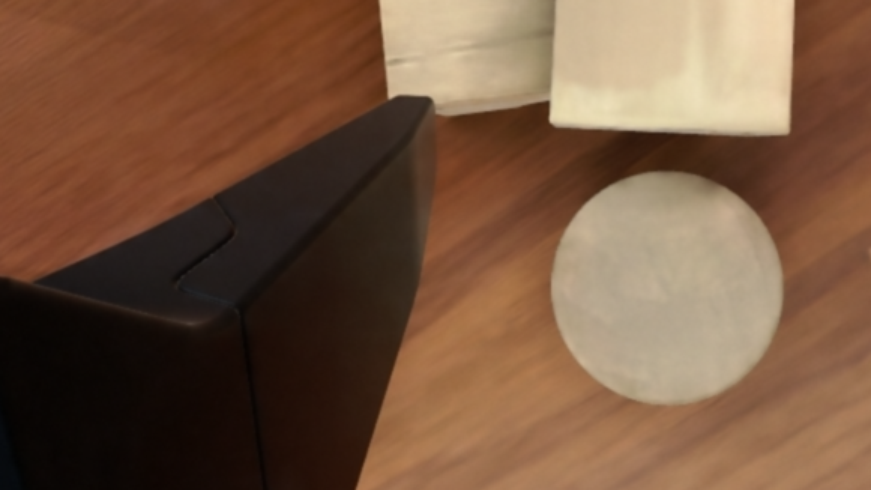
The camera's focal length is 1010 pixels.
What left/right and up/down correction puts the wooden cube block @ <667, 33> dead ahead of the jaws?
Left by 0 mm; up by 7 mm
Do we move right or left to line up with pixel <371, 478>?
Left
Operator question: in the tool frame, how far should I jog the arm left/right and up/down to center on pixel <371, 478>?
Left by 49 mm; down by 97 mm
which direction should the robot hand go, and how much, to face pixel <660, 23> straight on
Left by 1 mm; up by 8 mm
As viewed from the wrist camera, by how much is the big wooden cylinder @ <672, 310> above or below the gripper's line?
Down by 30 mm
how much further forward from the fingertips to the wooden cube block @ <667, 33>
17 mm
